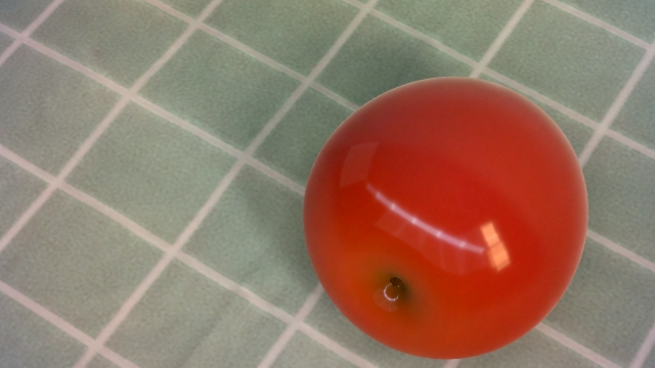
Question: the depth at the red apple located at (461,258)?
Answer: 333 mm

Question: Between the red apple located at (461,258) and the spot at (388,133), how far is it?
Answer: 40 mm

Question: What is the distance between the spot at (434,100) and the spot at (204,36), measured point to point?
Answer: 128 mm

Question: Compute the depth of the spot at (434,100) in camera coordinates.
Answer: 350 mm

Question: From where this photo was taken, how far away is the spot at (643,77)?
Answer: 445 mm

Question: How far does the spot at (244,185) sit from the spot at (643,77)?
Answer: 143 mm

